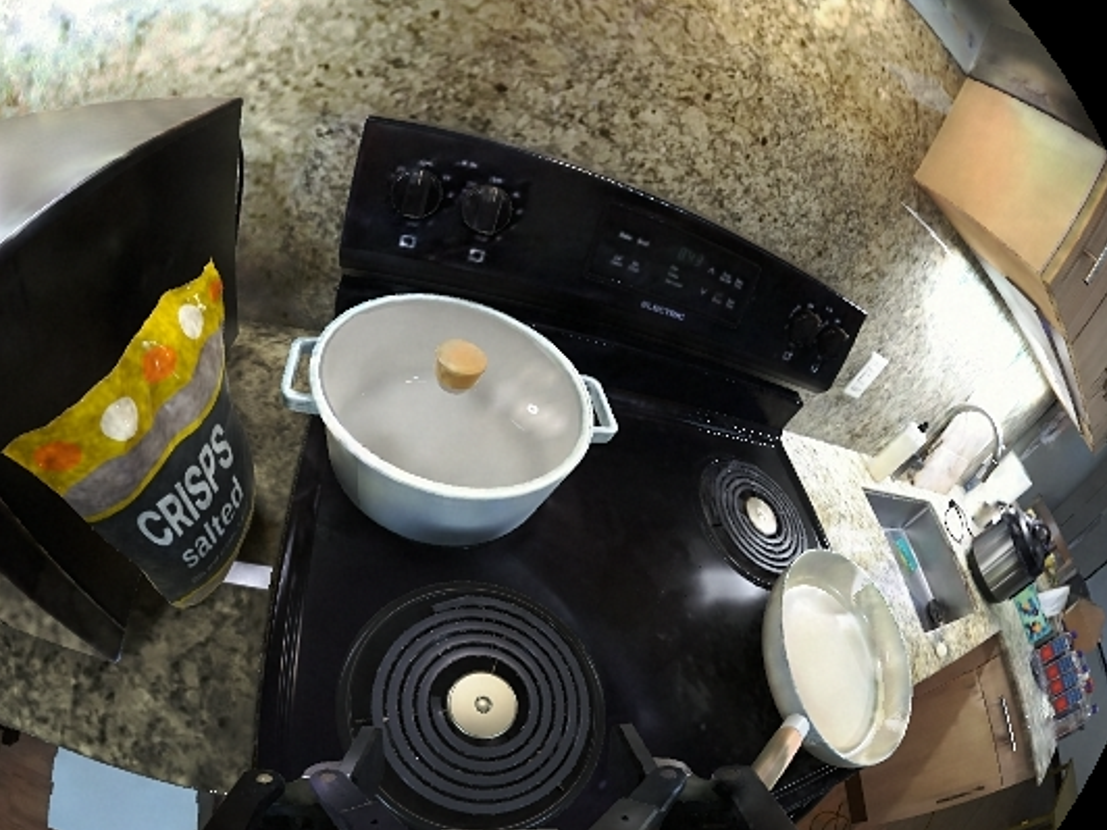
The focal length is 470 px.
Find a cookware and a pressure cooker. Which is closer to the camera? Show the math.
Cookware: pixel (523, 404), depth ~ 39.7 cm
Pressure cooker: pixel (991, 560), depth ~ 78.8 cm
Depths: 39.7 < 78.8
Answer: cookware
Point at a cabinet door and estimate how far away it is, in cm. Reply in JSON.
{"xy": [929, 745], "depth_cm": 87.8}
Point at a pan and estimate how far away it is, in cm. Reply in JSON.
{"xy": [839, 608], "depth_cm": 50.1}
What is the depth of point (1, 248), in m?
0.125
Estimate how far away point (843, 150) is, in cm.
43.9
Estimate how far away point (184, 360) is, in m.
0.253
